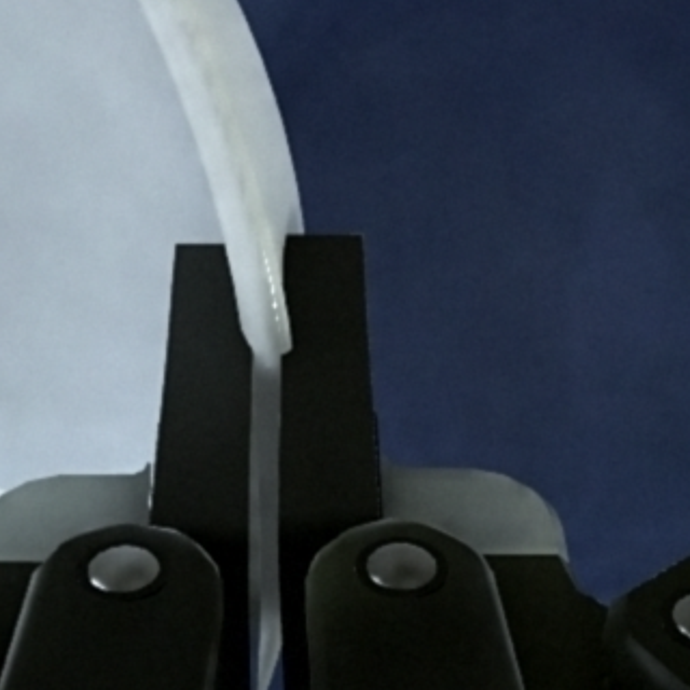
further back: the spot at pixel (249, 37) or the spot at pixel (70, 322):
The spot at pixel (70, 322)
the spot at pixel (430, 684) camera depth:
11 cm
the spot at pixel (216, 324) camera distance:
15 cm
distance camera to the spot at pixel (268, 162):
15 cm
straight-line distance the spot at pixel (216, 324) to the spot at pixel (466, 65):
14 cm
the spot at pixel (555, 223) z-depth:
29 cm
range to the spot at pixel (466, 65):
28 cm
